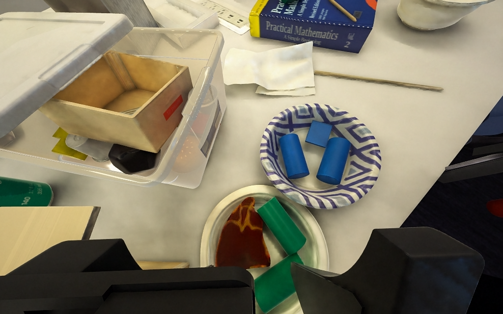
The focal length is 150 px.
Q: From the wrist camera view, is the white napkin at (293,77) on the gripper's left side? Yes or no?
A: no
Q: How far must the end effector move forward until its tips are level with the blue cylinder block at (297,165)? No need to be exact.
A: 0.08 meters
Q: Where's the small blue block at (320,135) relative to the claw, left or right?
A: right
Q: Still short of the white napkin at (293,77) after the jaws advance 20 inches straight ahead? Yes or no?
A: no
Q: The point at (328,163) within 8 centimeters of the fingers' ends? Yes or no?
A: no
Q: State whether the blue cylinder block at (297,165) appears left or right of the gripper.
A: right
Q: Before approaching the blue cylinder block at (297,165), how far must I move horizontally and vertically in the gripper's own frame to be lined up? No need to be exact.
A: right: 0.06 meters / up: 0.07 meters
